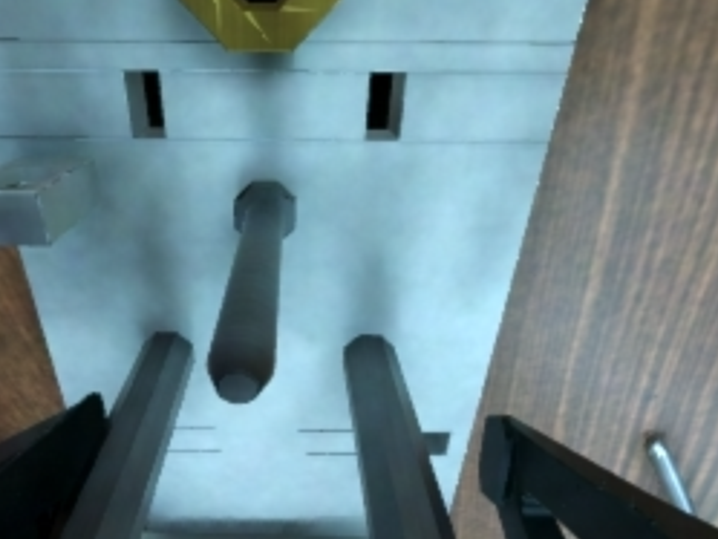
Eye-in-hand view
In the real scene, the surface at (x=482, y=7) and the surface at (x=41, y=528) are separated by 0.122m, point to point.
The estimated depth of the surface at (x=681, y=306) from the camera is 0.155m.
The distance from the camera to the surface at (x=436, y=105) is 0.089m.
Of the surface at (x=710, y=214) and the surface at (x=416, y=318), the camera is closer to the surface at (x=416, y=318).
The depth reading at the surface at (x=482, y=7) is 0.082m.
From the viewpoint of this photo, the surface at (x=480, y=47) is 0.086m away.
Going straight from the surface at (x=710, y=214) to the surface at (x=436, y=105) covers 0.092m.
